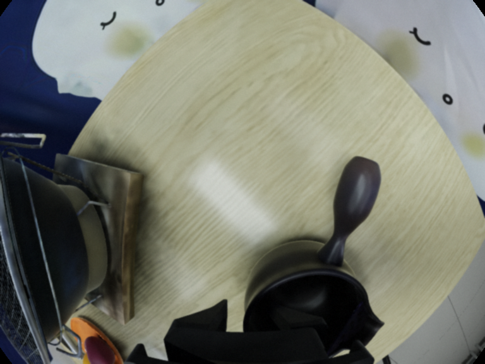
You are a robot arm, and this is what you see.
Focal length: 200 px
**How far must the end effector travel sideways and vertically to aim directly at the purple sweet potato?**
left: 239 mm and down: 176 mm

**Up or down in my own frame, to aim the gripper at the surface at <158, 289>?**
down

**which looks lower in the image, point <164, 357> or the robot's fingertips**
point <164, 357>

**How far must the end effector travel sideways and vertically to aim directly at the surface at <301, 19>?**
right: 77 mm and up: 326 mm

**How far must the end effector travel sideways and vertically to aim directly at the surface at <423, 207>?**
right: 219 mm and up: 73 mm

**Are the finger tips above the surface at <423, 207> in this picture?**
no

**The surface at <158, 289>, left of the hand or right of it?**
left

